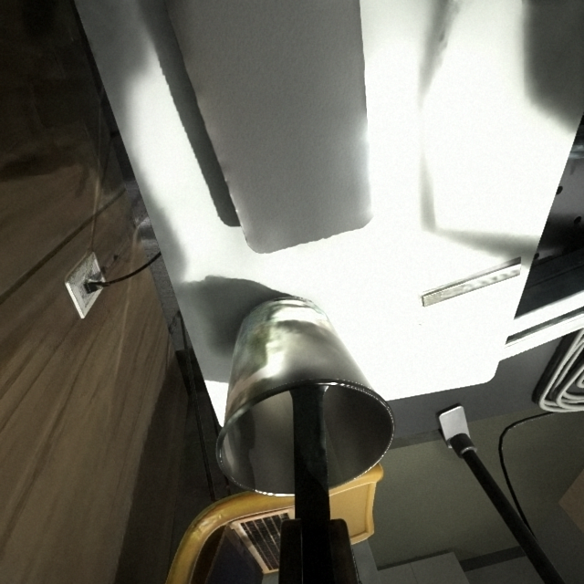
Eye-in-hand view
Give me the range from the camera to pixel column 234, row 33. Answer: 91 mm.
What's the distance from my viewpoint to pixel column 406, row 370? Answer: 218 mm.
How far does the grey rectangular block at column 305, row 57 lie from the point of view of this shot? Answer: 96 mm.
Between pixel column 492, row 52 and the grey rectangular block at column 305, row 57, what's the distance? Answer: 86 mm.
